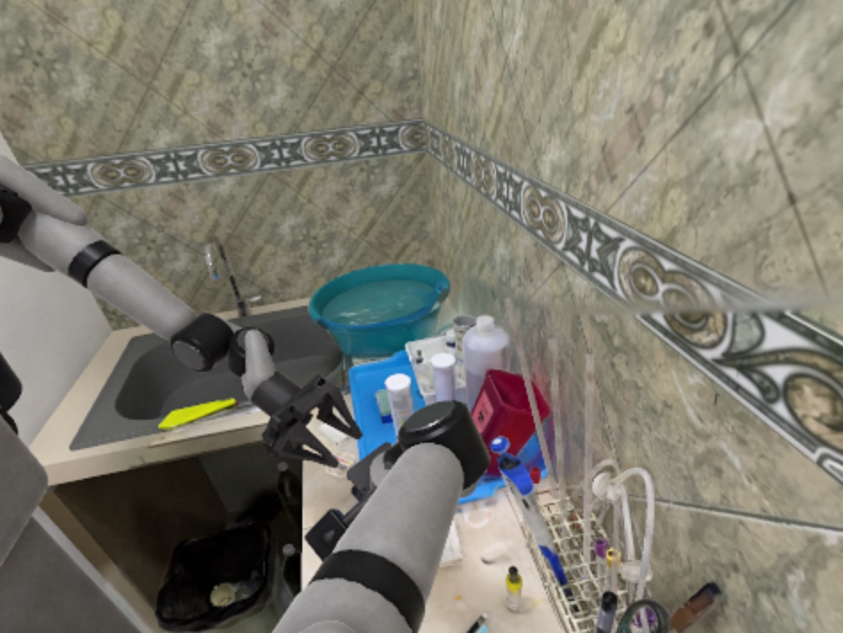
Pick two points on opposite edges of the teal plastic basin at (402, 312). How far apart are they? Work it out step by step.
Physical size ≈ 32.0 cm
Edges: (307, 311), (441, 311)
Size in the image = 441 - 307 = 134 px
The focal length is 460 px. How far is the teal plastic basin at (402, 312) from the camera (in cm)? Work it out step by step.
Distance from the camera = focal length × physical size / size in the image = 460 × 32.0 / 134 = 109.9 cm
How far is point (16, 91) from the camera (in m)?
1.013
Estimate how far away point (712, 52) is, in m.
0.308
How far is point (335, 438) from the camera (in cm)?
88.5
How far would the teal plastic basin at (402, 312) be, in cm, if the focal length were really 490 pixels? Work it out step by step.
Distance from the camera = focal length × physical size / size in the image = 490 × 32.0 / 134 = 117.0 cm
